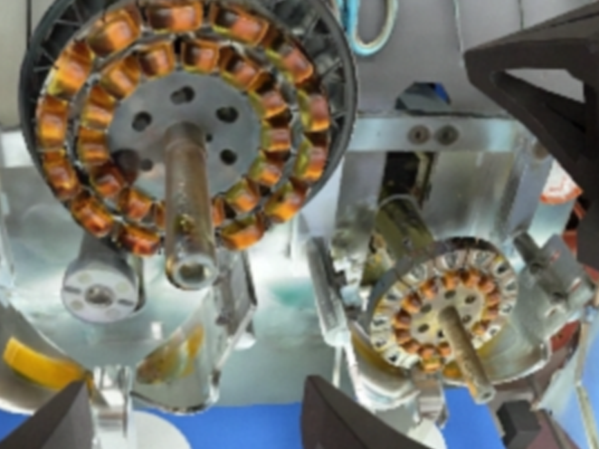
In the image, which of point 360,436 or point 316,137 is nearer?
point 360,436

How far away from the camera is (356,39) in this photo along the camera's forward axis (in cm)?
42.9

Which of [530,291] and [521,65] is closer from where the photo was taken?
[521,65]

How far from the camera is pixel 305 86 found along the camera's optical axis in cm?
24.1

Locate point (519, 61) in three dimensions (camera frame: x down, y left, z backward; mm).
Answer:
(-58, -81, -192)

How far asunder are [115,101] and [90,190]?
0.150 ft

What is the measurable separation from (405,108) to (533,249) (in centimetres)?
16.8

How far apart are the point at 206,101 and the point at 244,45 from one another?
29 mm

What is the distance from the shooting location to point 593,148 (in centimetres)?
18.2

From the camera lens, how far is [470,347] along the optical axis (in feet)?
1.348

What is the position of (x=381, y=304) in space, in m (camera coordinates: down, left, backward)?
(0.060, -0.062, -0.429)

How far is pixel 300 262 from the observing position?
48.5 centimetres

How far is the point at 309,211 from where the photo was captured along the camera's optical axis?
1.498ft

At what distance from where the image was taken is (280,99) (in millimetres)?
236

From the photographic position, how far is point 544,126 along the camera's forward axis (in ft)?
0.658

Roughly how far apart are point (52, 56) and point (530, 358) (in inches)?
16.75

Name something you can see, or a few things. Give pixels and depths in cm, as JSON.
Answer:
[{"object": "copper stator", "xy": [153, 173], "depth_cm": 25.2}]

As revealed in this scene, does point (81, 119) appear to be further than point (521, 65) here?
Yes
